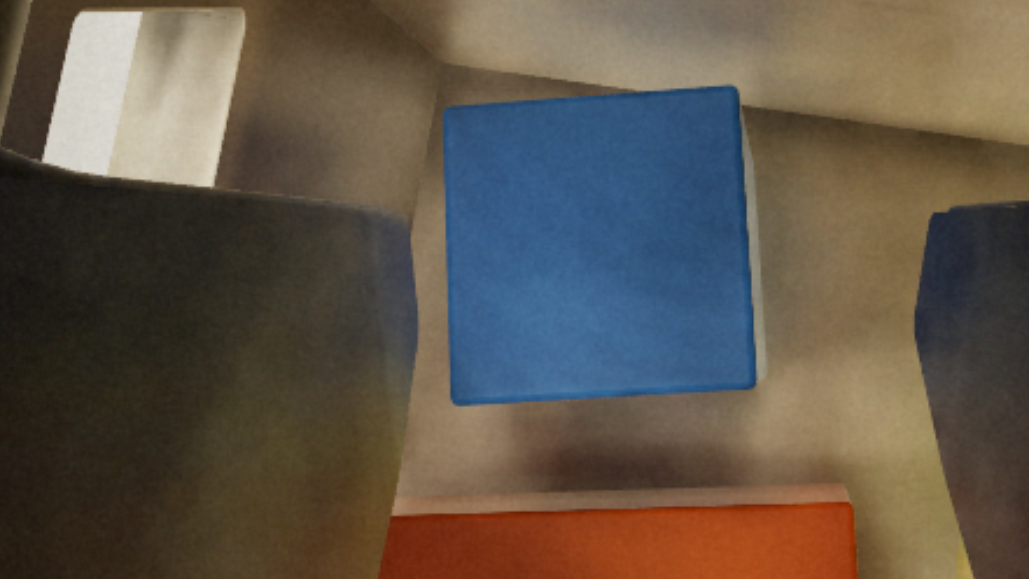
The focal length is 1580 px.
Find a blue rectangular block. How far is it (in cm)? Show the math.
Location: (575, 227)
Endpoints: (445, 255), (758, 236)
Span in the image = √((758 - 445)² + (255 - 236)²) = 314 px
True span ≈ 3.0 cm
Distance = focal length × true span / span in the image = 1580 × 3.0 / 314 = 15.1 cm
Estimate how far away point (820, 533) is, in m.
0.175
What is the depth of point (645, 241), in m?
0.152
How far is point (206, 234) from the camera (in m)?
0.062
